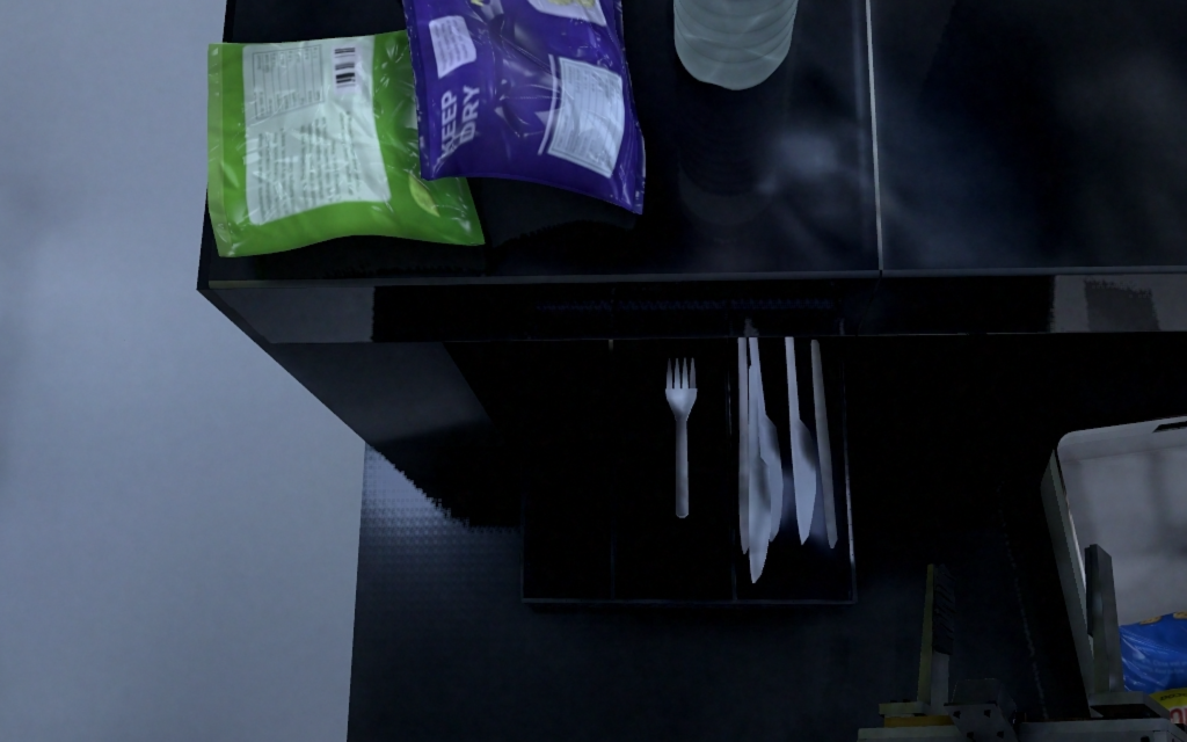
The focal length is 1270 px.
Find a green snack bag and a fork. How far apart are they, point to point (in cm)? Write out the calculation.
Green snack bag: pixel (283, 103), depth ≈ 62.1 cm
Fork: pixel (683, 407), depth ≈ 103.0 cm
Gap across the image ≈ 27.6 cm
Depth gap = 103.0 - 62.1 = 40.9 cm
Distance = √(gap across the image² + depth gap²) = √(27.6² + 40.9²) = 49.3 cm
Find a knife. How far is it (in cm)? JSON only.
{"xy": [744, 489], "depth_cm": 100.7}
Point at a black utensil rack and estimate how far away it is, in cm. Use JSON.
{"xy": [618, 456], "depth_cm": 102.5}
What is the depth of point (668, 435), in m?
1.026
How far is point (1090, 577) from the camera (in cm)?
66.2
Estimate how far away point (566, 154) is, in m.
0.612
